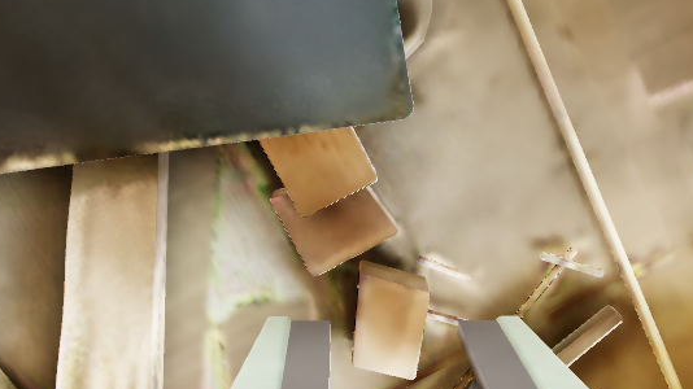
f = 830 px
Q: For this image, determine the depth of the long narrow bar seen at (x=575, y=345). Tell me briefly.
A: 17.3 cm.
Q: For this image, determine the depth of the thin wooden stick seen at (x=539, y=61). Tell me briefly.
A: 16.9 cm.
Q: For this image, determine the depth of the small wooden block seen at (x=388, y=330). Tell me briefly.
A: 16.7 cm.
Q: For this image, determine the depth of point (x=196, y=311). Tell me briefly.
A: 17.9 cm.
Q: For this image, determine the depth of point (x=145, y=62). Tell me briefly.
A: 15.4 cm.
